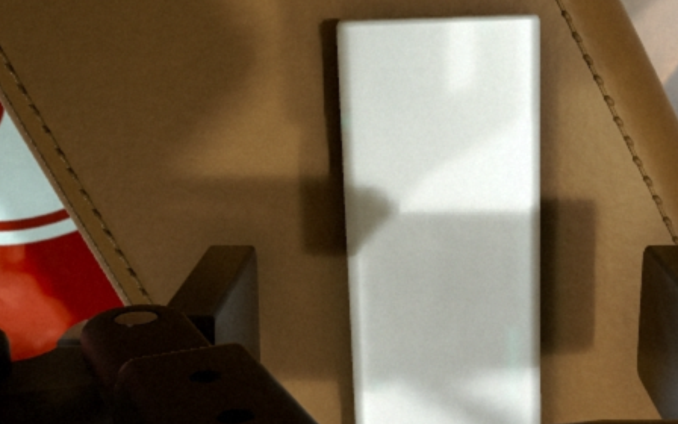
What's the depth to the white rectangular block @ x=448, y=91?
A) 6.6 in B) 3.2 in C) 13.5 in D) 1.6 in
A
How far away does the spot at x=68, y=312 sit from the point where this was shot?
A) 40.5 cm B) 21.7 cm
A
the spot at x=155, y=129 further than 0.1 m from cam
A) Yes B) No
A
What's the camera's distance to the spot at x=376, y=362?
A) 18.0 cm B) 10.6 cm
A
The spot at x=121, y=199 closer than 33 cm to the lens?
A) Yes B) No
A
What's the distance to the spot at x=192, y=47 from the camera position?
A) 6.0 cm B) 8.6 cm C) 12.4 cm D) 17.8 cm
D
